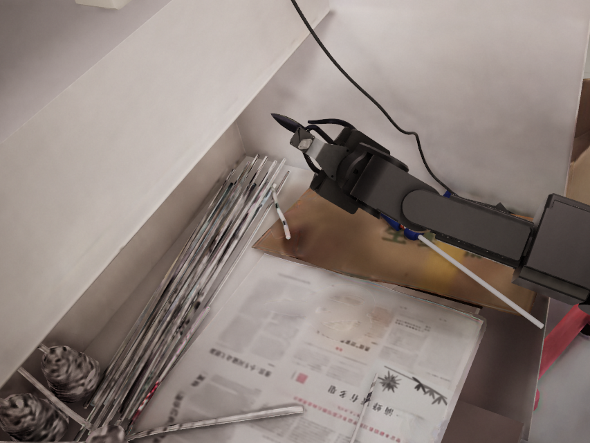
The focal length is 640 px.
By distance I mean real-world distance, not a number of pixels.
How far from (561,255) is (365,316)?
1.052ft

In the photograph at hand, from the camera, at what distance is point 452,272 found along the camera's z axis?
36.72 inches

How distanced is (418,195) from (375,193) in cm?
5.3

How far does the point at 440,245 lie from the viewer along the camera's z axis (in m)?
0.974

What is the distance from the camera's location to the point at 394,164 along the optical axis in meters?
0.771

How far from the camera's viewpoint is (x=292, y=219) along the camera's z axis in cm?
108.4

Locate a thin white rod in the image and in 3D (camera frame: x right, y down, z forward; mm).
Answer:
(493, 290), at (279, 97, 883)

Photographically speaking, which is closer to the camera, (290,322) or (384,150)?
(384,150)

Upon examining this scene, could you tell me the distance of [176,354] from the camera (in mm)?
938

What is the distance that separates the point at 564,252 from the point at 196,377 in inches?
20.74

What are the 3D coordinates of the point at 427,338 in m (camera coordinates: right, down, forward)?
(0.187, 0.164, 0.887)

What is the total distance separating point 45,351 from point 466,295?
1.917ft

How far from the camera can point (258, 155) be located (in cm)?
120.6

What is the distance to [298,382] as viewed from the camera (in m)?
0.881

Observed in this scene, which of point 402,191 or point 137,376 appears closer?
point 402,191

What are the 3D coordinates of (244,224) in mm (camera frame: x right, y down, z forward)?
(-86, 5, 1092)

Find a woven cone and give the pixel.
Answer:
(70, 367)

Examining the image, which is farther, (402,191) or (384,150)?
(384,150)

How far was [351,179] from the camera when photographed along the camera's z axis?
2.662 feet

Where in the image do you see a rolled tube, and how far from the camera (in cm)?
(281,165), 118.0 cm
